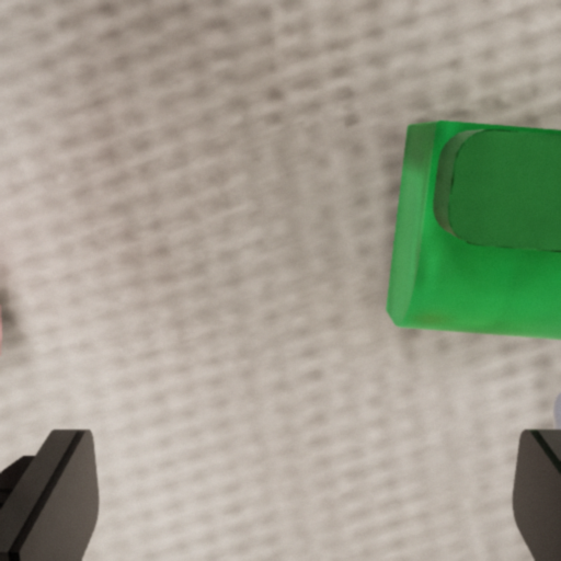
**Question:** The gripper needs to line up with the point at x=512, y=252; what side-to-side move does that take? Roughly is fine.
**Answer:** 6 cm to the right, more or less.

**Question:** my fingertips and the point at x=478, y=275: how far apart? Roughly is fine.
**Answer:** The fingertips are 7 cm from the point at x=478, y=275.

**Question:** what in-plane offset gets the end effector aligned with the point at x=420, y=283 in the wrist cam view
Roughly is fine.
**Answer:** You'd go 3 cm to the right and 2 cm up.

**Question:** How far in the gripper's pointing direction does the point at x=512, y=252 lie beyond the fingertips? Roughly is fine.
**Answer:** 5 cm forward.

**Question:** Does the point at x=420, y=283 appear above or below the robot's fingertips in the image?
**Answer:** The point at x=420, y=283 appears above the robot's fingertips in the image.

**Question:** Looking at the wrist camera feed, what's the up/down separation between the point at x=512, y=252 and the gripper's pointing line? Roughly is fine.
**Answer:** Nudge it 3 cm up.

